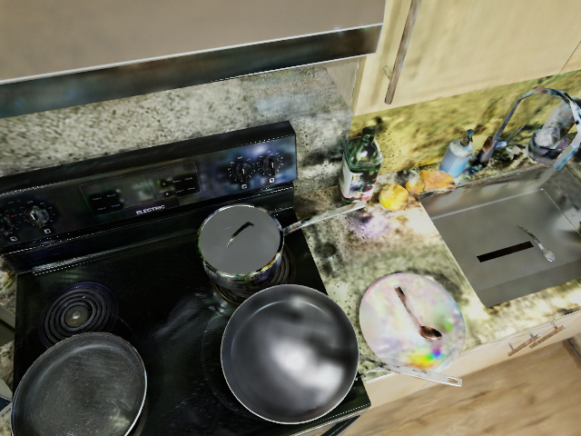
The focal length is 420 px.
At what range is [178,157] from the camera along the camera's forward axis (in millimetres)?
963

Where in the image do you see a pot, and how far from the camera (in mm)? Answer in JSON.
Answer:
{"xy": [257, 281], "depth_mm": 1048}

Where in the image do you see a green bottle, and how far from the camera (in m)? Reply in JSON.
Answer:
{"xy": [365, 157], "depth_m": 1.145}

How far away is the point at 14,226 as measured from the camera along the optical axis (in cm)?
94.5

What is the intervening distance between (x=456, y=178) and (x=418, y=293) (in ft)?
1.530

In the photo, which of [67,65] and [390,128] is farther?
[390,128]

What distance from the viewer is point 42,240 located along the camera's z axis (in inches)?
41.25

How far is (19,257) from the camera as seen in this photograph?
1050mm

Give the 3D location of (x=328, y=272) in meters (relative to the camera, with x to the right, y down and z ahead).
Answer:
(0.106, 0.155, 1.187)

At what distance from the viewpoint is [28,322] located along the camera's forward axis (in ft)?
3.370

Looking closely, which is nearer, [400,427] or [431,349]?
[431,349]

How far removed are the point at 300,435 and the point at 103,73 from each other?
0.883 meters

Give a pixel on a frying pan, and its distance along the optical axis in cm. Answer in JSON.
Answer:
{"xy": [309, 353], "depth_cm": 99.4}

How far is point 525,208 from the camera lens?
5.149 ft

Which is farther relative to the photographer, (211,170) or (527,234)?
(527,234)

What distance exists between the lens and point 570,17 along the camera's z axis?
67.2 centimetres

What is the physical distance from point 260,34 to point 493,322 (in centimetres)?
103.7

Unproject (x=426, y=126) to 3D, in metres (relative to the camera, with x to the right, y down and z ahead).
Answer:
(0.408, -0.274, 1.263)

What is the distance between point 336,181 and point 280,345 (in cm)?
57.6

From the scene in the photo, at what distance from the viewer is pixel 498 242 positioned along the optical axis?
4.869 ft
